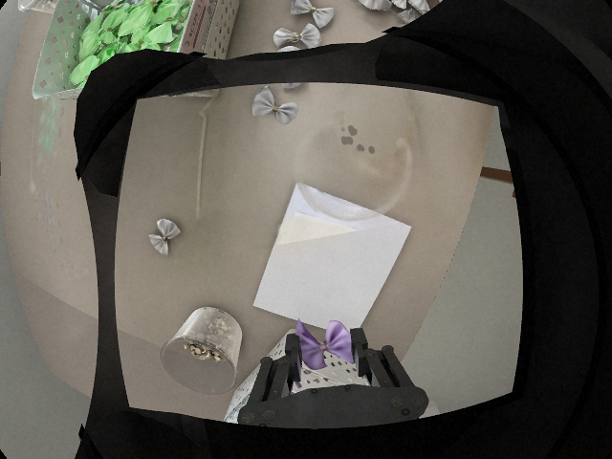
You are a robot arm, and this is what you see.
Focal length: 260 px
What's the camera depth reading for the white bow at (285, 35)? approx. 21 cm
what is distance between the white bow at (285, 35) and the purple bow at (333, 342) approx. 27 cm
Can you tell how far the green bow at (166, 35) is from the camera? approx. 16 cm
